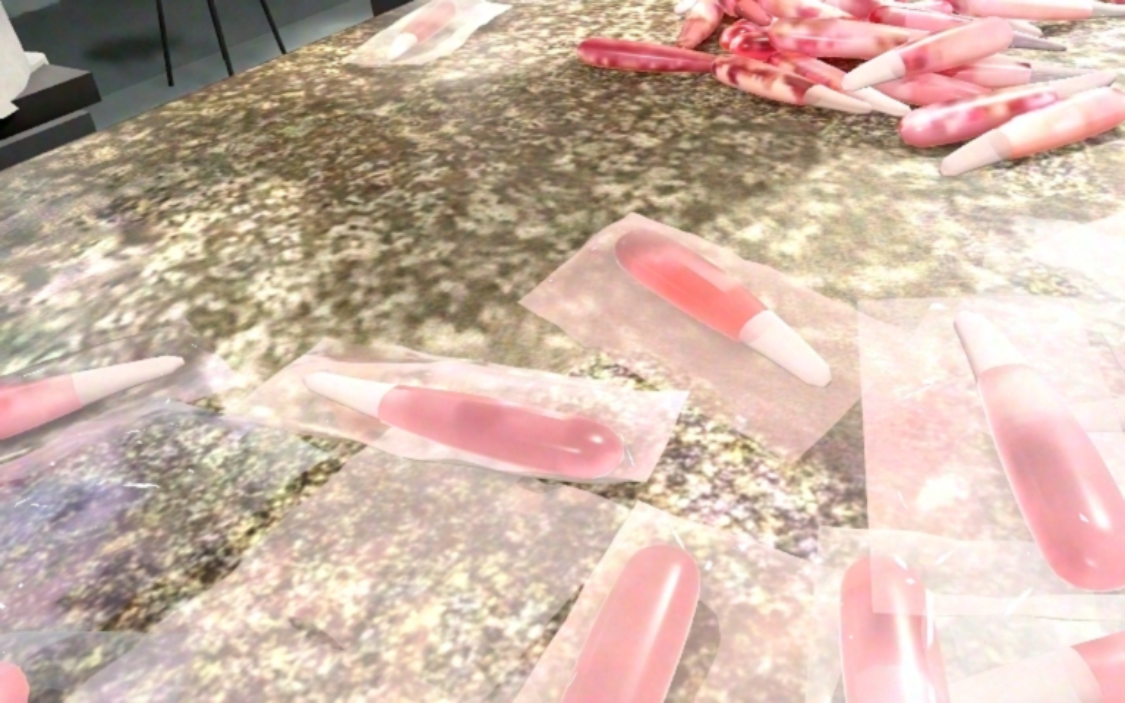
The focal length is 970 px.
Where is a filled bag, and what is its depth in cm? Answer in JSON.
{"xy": [554, 438], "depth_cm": 24.1}
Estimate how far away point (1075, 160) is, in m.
0.40
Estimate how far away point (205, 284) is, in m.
0.37
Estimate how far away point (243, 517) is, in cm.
25.9
